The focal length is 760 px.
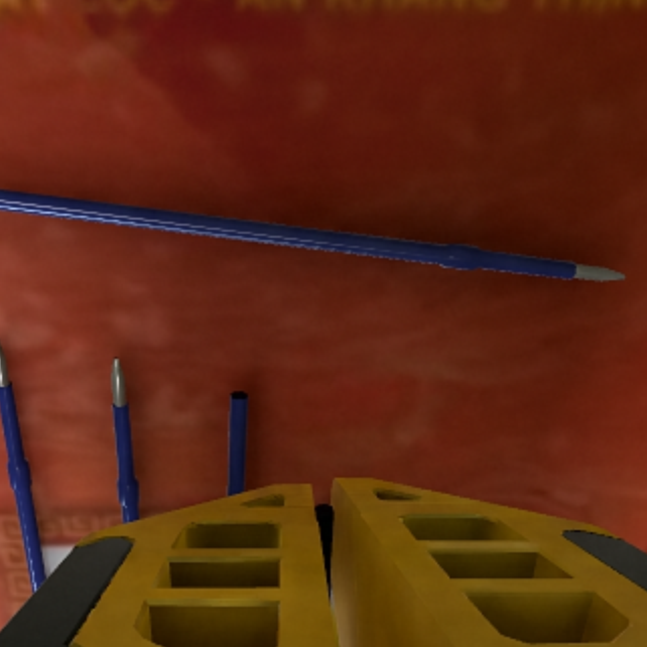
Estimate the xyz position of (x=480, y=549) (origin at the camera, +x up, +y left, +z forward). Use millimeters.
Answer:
(-22, -15, 74)

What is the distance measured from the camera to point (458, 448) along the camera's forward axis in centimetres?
13.7

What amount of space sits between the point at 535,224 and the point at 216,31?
56 mm

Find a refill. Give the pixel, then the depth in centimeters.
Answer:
[125, 454], 12.8 centimeters

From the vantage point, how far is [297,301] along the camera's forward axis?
0.12 meters

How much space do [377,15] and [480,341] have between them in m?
0.05

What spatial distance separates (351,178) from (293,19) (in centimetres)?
2.3

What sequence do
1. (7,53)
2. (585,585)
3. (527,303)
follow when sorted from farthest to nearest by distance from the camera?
(527,303) → (7,53) → (585,585)

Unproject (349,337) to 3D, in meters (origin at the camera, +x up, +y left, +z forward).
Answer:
(-0.002, -0.004, 0.126)

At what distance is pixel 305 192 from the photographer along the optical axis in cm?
11.6

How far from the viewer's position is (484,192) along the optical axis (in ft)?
0.39

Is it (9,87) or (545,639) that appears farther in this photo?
(9,87)

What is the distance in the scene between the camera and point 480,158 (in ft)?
0.38

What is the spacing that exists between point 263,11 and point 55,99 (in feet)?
0.10

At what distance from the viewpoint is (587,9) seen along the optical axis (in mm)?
110

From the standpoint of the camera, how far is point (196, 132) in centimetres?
11.1

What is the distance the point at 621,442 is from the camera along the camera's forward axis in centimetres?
13.9

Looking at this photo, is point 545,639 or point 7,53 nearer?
point 545,639
